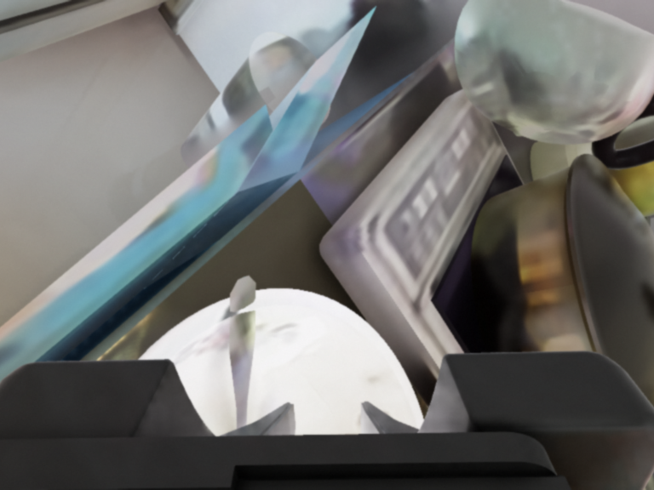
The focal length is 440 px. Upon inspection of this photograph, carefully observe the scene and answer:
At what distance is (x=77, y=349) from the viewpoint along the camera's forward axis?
0.469 meters

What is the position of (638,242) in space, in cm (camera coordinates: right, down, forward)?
(24.5, -0.2, 35.2)

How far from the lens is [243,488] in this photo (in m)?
0.039

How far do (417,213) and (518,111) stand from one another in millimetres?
173

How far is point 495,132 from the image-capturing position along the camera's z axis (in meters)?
0.486

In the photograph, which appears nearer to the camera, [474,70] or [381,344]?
[381,344]

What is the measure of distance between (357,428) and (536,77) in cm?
31.8

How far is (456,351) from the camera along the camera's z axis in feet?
1.096

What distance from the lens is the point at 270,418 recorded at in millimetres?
123

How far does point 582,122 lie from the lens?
1.238ft

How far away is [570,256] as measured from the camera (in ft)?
1.012

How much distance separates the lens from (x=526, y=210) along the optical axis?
35.9 centimetres

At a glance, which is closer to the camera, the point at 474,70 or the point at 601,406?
the point at 601,406

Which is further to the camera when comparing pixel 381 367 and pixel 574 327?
pixel 574 327

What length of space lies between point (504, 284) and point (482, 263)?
2.8cm

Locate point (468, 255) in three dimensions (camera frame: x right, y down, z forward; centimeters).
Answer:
(11.9, 0.9, 37.3)
